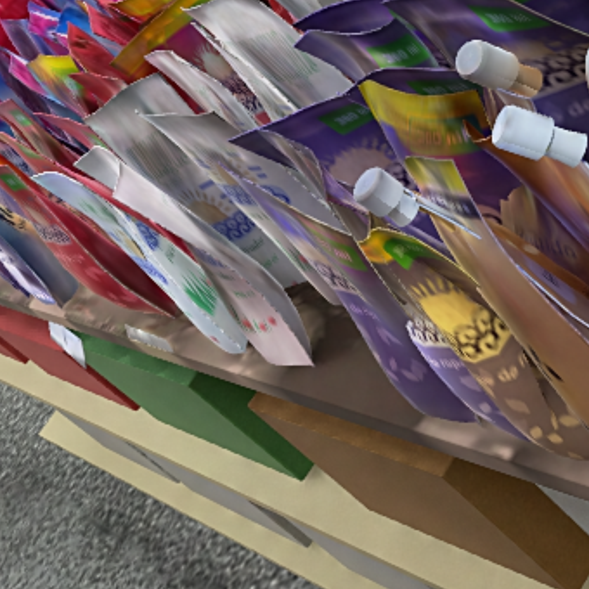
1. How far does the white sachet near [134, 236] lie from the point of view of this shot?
around 902 mm
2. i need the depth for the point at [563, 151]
around 505 mm
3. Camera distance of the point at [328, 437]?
around 1167 mm
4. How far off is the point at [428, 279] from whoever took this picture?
around 612 mm
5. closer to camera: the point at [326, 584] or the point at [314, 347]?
the point at [314, 347]
